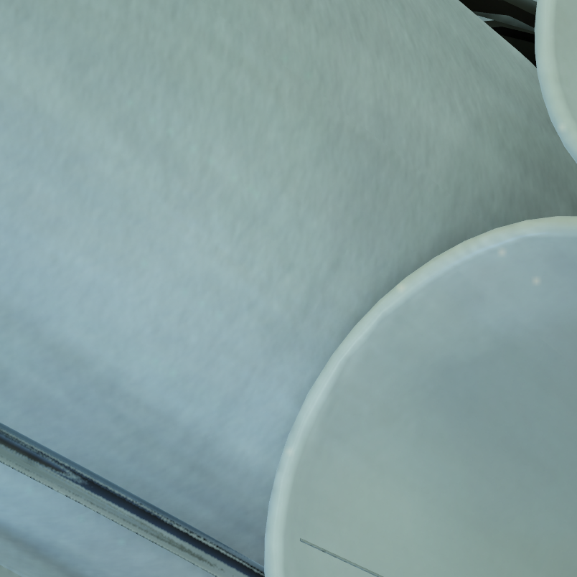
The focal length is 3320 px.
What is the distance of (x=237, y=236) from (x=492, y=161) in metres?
0.067

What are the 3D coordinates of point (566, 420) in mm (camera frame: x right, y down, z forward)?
(46, 22, 551)

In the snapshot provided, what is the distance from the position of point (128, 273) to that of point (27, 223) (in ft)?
0.073

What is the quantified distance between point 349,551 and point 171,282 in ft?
0.172

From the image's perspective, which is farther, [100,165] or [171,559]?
[171,559]

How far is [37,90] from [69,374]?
54 mm

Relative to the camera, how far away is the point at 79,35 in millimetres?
491

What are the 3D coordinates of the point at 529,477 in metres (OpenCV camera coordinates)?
(0.040, 0.032, 0.555)

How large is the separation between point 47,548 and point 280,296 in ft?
0.223

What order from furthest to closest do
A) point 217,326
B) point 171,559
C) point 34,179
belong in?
point 171,559
point 217,326
point 34,179

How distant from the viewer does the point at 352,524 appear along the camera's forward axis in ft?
1.744

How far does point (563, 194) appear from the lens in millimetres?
591

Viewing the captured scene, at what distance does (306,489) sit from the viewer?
52.5 cm

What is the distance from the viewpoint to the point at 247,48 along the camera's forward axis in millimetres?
519

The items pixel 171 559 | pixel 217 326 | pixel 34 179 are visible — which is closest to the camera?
pixel 34 179

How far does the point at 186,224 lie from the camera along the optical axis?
51.6 centimetres

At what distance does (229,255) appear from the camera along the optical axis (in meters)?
0.524

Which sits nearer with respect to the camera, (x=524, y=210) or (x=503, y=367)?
(x=503, y=367)

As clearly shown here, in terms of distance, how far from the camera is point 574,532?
56.5 cm

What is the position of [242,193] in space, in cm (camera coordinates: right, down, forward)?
(-0.7, -1.5, 52.2)

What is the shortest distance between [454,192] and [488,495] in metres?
0.052

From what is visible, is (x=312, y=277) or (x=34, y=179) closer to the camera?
(x=34, y=179)

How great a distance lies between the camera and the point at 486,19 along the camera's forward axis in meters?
0.695
